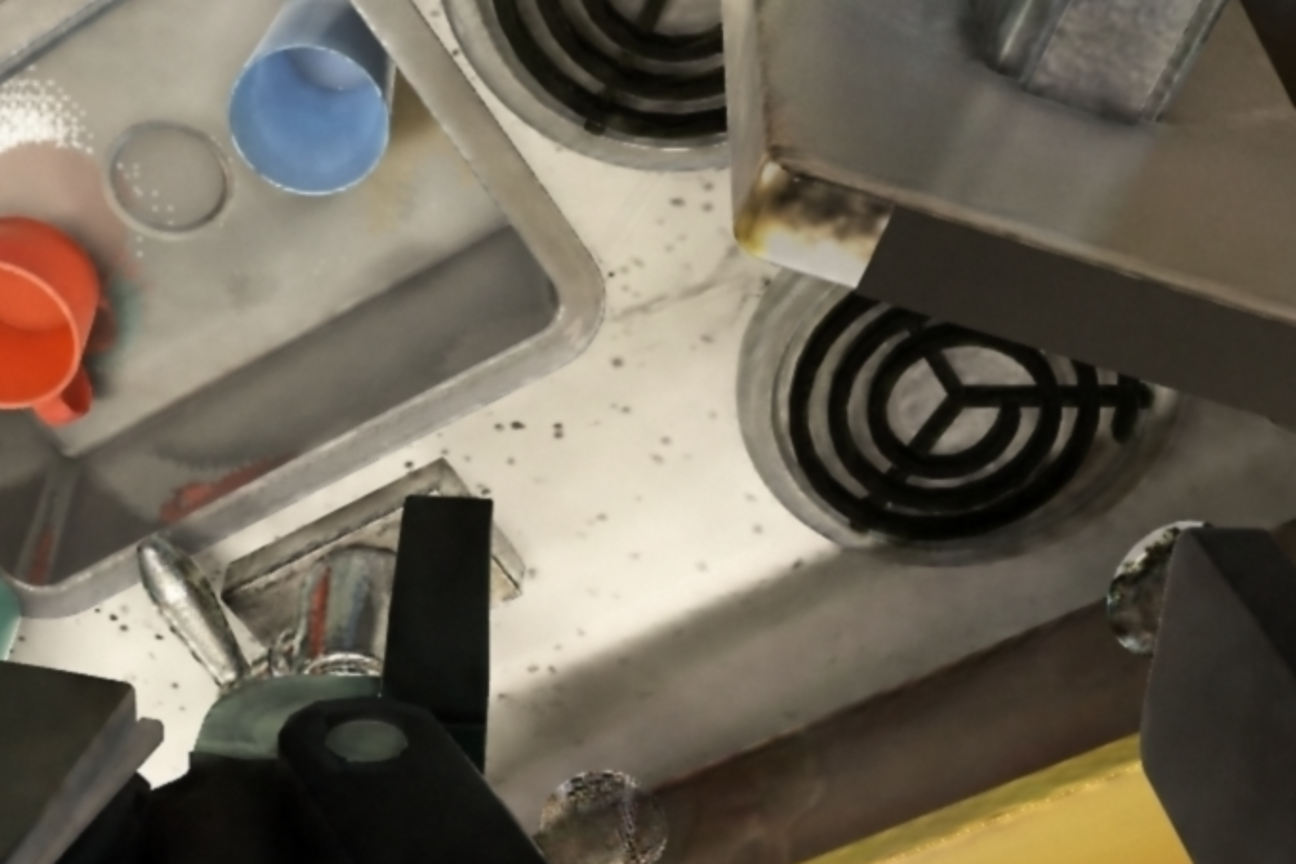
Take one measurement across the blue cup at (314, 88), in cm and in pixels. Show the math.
True size ~ 4.6 cm
Edges: (255, 51), (389, 136)
Size in pixels = sqrt((389 - 255)**2 + (136 - 51)**2) = 159 px
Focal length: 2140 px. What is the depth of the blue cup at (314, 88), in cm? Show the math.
Distance from the camera = focal length * true size / size in pixels = 2140 * 4.6 / 159 = 61.9 cm
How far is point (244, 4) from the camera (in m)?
0.676
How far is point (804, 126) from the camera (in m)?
0.181
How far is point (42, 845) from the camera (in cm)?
11.1
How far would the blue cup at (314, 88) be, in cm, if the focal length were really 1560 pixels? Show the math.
Distance from the camera = focal length * true size / size in pixels = 1560 * 4.6 / 159 = 45.1 cm
